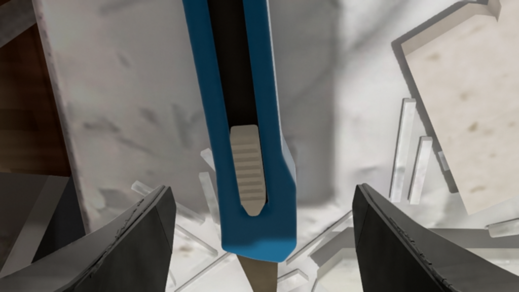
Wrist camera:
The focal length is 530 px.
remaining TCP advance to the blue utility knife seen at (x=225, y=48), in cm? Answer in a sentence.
Along the tool axis, the blue utility knife seen at (x=225, y=48) sits beyond the tool tip by 2.4 centimeters.
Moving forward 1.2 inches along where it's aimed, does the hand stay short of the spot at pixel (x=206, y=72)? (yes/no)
No.
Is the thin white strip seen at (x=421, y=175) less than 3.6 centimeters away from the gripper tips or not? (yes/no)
No.
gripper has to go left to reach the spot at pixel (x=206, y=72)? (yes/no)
Yes.
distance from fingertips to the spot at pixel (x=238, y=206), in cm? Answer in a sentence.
The distance separating the spot at pixel (x=238, y=206) from the fingertips is 3.1 centimeters.
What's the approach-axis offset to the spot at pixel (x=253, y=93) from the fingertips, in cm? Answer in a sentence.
Moving straight along its axis, the tool tip reaches the level of the spot at pixel (x=253, y=93) after 2.1 centimeters.
